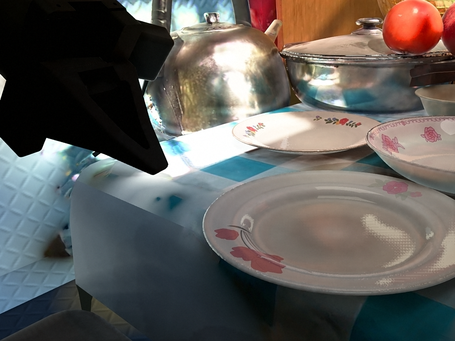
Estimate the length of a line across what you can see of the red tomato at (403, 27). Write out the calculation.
Real size ~ 6.8 cm
Endpoints: (382, 27), (442, 27)
Size in pixels = 442 - 382 = 60 px
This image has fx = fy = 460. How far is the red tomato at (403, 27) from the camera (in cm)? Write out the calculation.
Distance = focal length * real size / size in pixels = 460 * 6.8 / 60 = 52.1 cm
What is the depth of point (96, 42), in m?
0.29
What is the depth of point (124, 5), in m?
0.86
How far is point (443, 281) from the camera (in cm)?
23.3
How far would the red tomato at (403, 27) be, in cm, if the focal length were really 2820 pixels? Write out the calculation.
Distance = focal length * real size / size in pixels = 2820 * 6.8 / 60 = 319.6 cm
